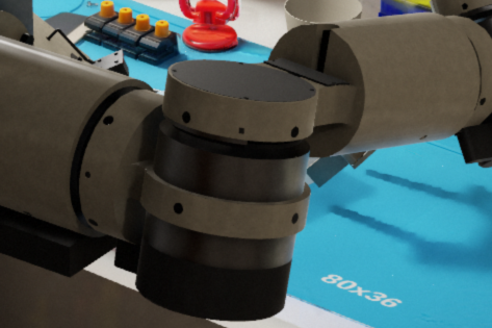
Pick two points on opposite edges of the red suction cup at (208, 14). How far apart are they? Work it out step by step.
Physical size: about 5.8 cm
Endpoints: (183, 14), (240, 14)
Size in the image = 240 - 183 = 57 px
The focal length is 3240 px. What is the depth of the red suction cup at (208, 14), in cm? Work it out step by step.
Distance = focal length * physical size / size in the image = 3240 * 5.8 / 57 = 329.7 cm
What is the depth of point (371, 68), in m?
2.328
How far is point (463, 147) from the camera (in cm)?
245.3
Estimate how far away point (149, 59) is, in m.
3.153
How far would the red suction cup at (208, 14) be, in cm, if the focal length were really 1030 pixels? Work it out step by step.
Distance = focal length * physical size / size in the image = 1030 * 5.8 / 57 = 104.8 cm
